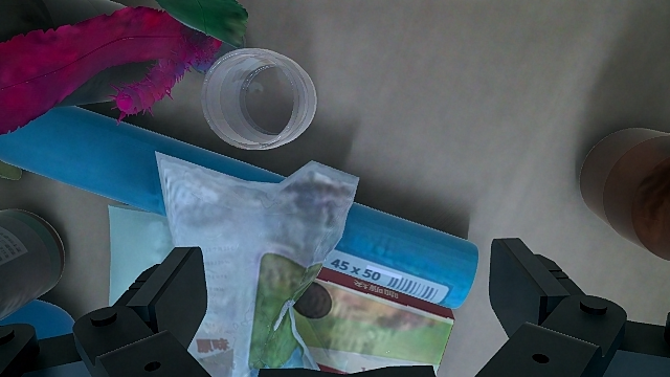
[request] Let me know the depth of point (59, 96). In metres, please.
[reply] 0.202 m, roughly.
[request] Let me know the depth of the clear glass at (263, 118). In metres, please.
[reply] 0.302 m, roughly.
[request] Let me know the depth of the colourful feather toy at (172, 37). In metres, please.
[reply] 0.255 m, roughly.
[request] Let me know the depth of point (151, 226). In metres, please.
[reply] 0.301 m, roughly.
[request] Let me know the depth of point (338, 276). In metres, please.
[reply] 0.310 m, roughly.
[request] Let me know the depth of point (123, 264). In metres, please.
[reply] 0.303 m, roughly.
